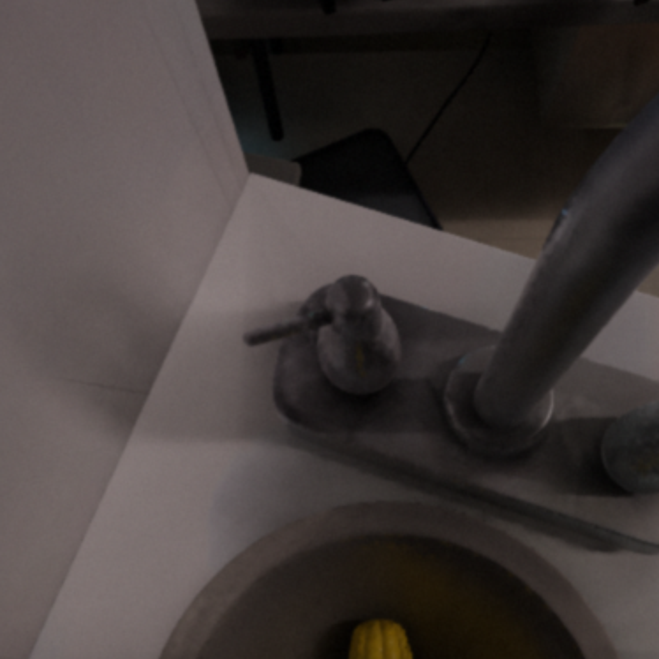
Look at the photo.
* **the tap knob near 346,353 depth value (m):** 0.183
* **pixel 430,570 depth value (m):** 0.218
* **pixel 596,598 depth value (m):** 0.185
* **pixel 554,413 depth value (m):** 0.199
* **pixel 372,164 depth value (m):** 1.177
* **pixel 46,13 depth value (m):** 0.150
